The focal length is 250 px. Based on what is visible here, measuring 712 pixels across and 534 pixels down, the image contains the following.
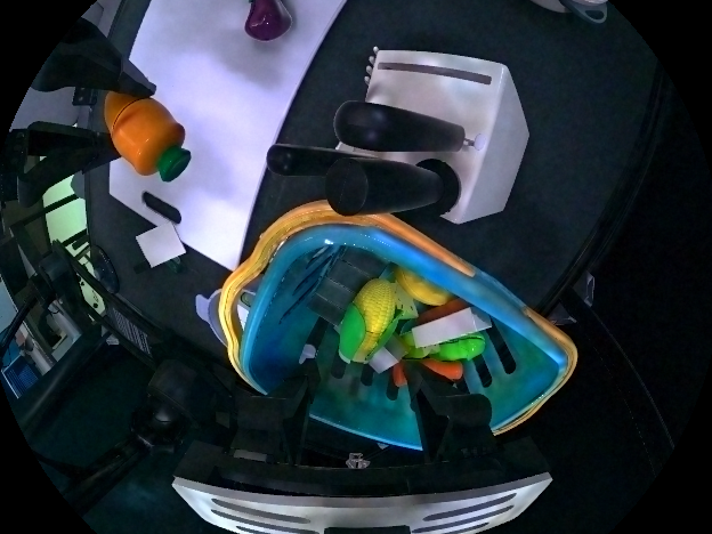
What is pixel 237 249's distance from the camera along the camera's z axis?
0.271 meters

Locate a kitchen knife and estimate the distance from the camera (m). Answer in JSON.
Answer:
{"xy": [361, 122], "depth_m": 0.047}

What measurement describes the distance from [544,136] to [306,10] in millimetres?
250

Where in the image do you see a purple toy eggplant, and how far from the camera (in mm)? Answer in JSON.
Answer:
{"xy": [264, 6], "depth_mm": 119}

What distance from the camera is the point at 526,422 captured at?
0.210m

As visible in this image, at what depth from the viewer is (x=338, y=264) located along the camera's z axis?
21.8cm

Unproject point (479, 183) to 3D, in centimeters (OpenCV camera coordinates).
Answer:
(5.1, -3.5, 9.3)

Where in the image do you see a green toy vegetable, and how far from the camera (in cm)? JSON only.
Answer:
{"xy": [469, 345], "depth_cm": 22.7}

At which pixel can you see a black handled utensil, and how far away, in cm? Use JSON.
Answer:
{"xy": [362, 197], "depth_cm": 5.6}

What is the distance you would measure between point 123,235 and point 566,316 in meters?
0.638

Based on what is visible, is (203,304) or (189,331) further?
(189,331)

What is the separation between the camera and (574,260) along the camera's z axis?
0.223 m

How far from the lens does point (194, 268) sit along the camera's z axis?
0.995 feet

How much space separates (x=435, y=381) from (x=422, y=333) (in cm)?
11.1

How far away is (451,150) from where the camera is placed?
7.7 cm

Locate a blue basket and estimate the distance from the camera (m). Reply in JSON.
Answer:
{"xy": [512, 398], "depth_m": 0.180}

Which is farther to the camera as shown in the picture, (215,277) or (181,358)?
(181,358)

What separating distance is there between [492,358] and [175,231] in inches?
15.78

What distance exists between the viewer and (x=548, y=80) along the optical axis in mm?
145

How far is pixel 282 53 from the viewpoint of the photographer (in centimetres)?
16.6

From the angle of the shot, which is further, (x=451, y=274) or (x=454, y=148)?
(x=451, y=274)

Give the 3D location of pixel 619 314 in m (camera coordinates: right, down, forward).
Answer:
(0.264, 0.047, 0.155)
